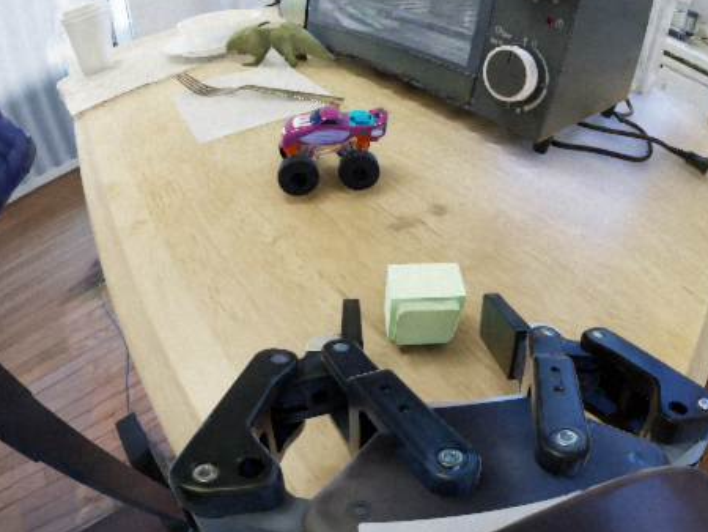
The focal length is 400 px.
| more distant: the point at column 480, row 493 or the paper napkin near column 250, row 107 | the paper napkin near column 250, row 107 |
| the white paper cup near column 87, row 41 vs the point at column 126, row 134 nearer | the point at column 126, row 134 |
| sensor-to-black power cord near column 700, row 164 distance | 0.28 meters |
| sensor-to-point at column 228, row 427 distance | 0.08 meters |
